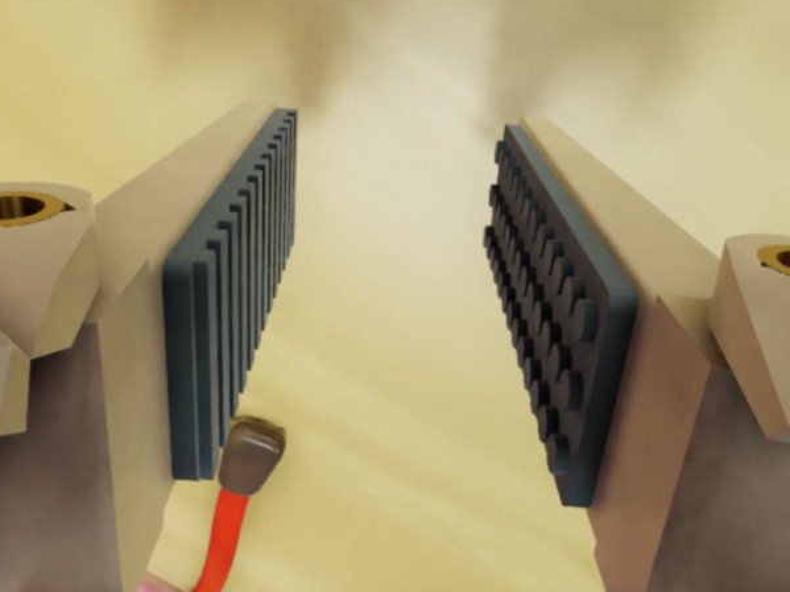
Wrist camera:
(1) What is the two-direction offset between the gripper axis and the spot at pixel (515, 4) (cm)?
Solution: The in-plane displacement from the gripper axis to the spot at pixel (515, 4) amounts to 2.1 cm right and 2.1 cm up.
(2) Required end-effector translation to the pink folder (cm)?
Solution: Head 3.5 cm left, 8.0 cm down and 3.7 cm forward.
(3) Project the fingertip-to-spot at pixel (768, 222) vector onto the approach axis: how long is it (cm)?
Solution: 3.5 cm.
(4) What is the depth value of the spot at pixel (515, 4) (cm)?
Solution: Depth: 12.9 cm.
